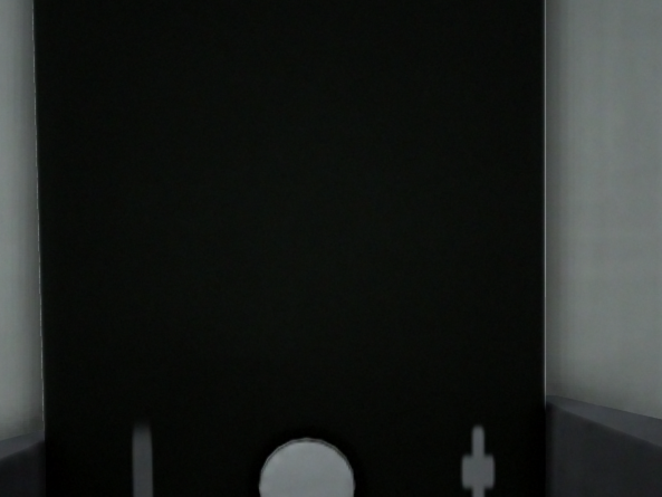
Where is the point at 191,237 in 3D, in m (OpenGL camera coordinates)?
(-0.011, 0.001, -0.103)

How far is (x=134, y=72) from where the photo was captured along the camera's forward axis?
0.10m

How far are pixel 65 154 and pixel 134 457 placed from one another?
0.080 ft

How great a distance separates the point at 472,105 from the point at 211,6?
2.1 cm

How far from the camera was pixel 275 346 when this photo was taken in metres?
0.10

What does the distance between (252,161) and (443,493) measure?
0.03m

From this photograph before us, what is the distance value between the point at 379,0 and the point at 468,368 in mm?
29

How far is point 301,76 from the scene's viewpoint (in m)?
0.10

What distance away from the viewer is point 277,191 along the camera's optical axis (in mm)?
103

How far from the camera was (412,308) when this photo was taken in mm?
103

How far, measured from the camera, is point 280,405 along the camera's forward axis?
10.4 cm

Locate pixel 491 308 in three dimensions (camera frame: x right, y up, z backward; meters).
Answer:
(0.013, -0.005, -0.103)

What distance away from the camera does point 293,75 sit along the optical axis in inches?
4.02

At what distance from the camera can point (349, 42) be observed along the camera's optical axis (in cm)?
10.2

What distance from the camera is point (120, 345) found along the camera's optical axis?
104 mm

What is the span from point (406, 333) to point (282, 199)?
0.01m

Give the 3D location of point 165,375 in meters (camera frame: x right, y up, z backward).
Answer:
(-0.013, -0.010, -0.104)
